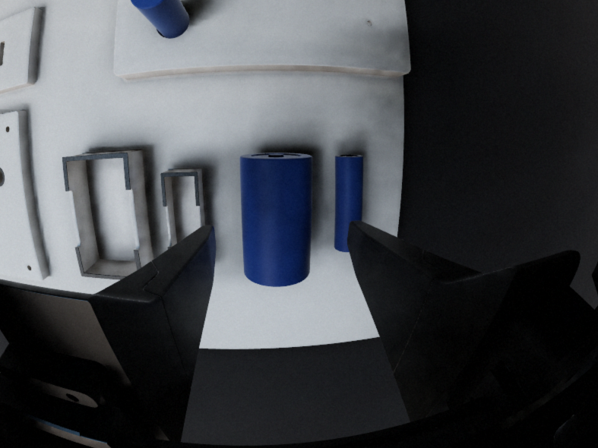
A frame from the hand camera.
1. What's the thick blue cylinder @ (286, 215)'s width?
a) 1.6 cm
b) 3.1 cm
b) 3.1 cm
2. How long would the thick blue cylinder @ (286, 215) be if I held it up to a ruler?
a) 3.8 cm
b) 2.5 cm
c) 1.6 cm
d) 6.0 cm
d) 6.0 cm
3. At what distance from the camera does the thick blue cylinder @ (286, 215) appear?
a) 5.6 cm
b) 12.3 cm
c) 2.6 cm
b) 12.3 cm
